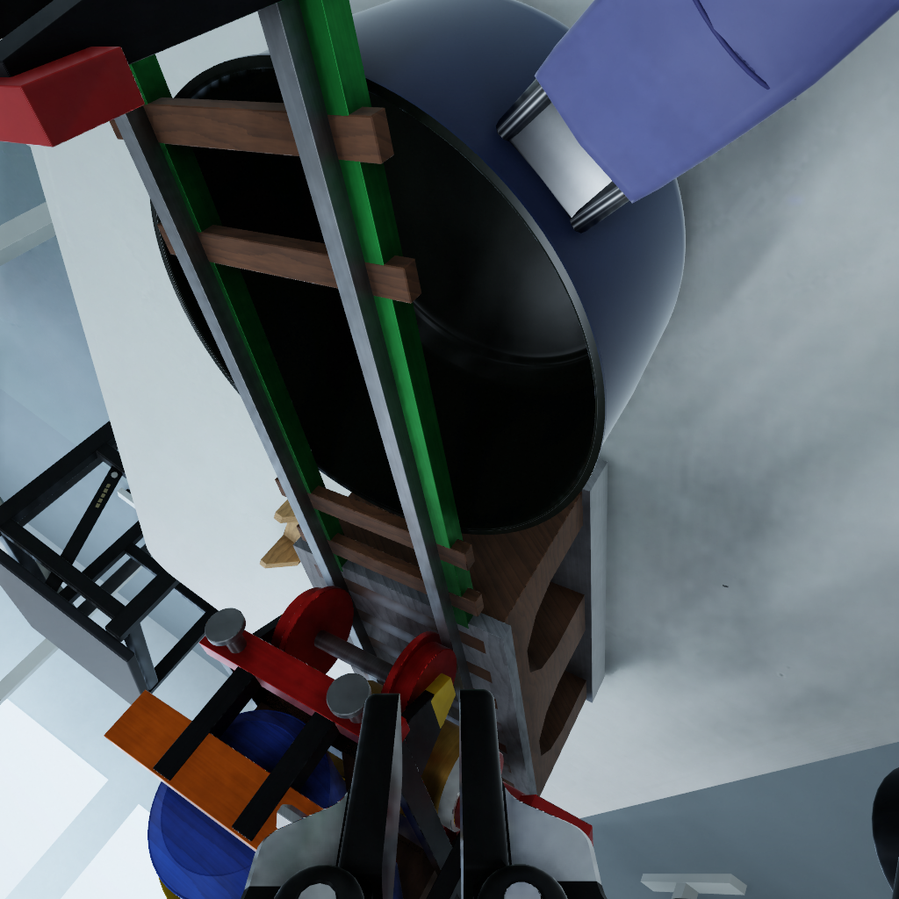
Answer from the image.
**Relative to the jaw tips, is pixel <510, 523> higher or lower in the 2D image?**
higher

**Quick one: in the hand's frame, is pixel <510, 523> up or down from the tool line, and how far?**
0.013 metres down

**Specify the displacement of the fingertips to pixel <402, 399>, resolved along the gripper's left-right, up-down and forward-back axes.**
0.010 metres left, 0.040 metres up, 0.088 metres forward

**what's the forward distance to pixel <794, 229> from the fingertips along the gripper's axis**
approx. 0.125 metres

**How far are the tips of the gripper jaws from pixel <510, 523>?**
approx. 0.115 metres

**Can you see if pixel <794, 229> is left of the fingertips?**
no

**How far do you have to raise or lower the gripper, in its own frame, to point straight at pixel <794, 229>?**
0.085 metres up

